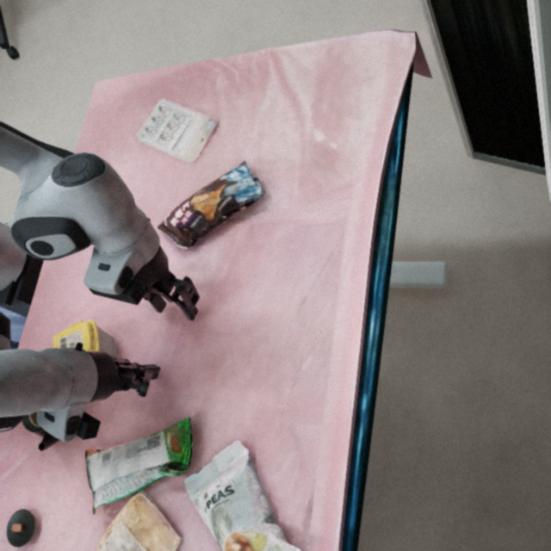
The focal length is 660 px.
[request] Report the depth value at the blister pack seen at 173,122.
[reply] Close to 1300 mm.
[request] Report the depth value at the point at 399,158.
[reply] Close to 1083 mm.
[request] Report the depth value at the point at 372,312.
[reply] Close to 1001 mm.
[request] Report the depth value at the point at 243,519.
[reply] Close to 933 mm.
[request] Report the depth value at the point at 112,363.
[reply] Close to 978 mm.
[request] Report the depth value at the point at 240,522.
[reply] Close to 932 mm.
